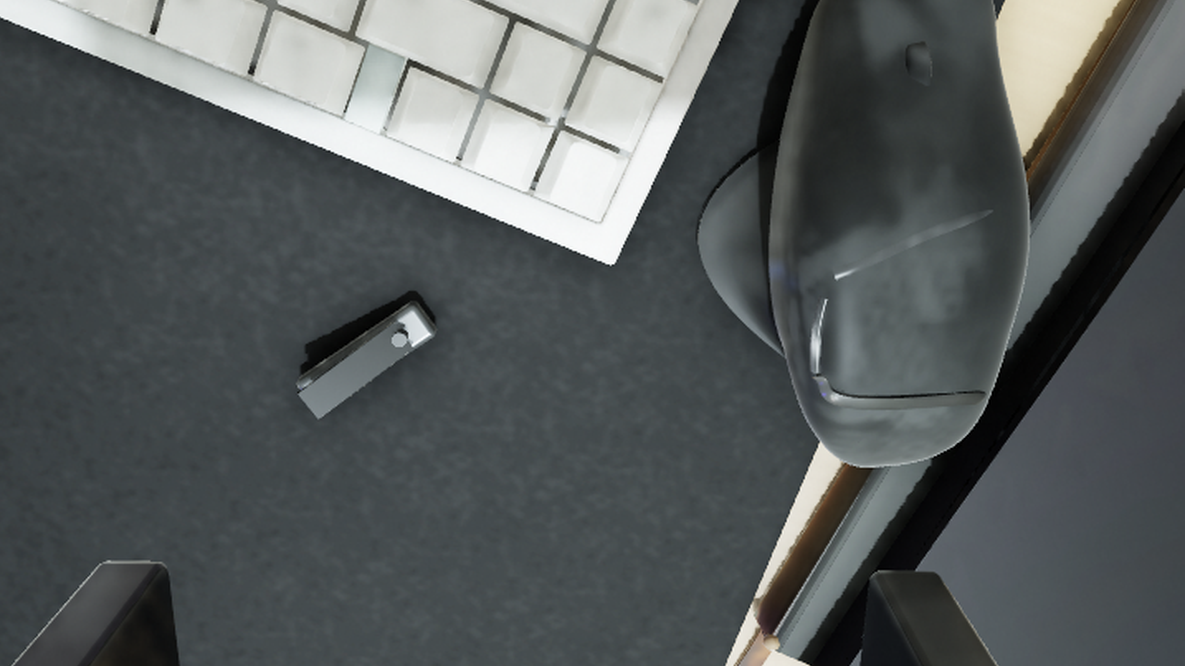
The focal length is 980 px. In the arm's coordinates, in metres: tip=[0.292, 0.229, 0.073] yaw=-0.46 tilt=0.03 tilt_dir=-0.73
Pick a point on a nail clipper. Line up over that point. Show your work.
Nail clipper: at (337, 371)
Where the gripper would land: (520, 292)
Gap right in the image ≈ -0.047 m
Gap up in the image ≈ -0.017 m
Image right, in the arm's axes = (cos(yaw), sin(yaw)) = (cos(-0.46), sin(-0.46)) = (0.896, -0.444)
Image up, in the arm's axes = (-sin(yaw), cos(yaw)) = (0.444, 0.896)
Move = gap right × image right + gap up × image up = -0.047 × (0.896, -0.444) + (-0.017) × (0.444, 0.896) = (-0.050, 0.006) m
Target = tip + move = (0.292, 0.229) + (-0.050, 0.006) = (0.242, 0.235) m
Distance to move = √((-0.050)² + 0.006²) = 0.050 m
Lined up already (within 0.02 m)? 0.050 ≥ 0.02, so no
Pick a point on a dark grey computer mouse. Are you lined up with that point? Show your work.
Dark grey computer mouse: at (883, 285)
Where the gripper would land: (520, 292)
Gap right in the image ≈ 0.082 m
Gap up in the image ≈ 0.014 m
Image right, in the arm's axes = (cos(yaw), sin(yaw)) = (cos(-0.46), sin(-0.46)) = (0.896, -0.444)
Image up, in the arm's axes = (-sin(yaw), cos(yaw)) = (0.444, 0.896)
Move = gap right × image right + gap up × image up = 0.082 × (0.896, -0.444) + 0.014 × (0.444, 0.896) = (0.080, -0.024) m
Target = tip + move = (0.292, 0.229) + (0.080, -0.024) = (0.372, 0.205) m
Distance to move = √(0.080² + (-0.024)²) = 0.084 m
Lined up (within 0.02 m)? 0.084 ≥ 0.02, so no
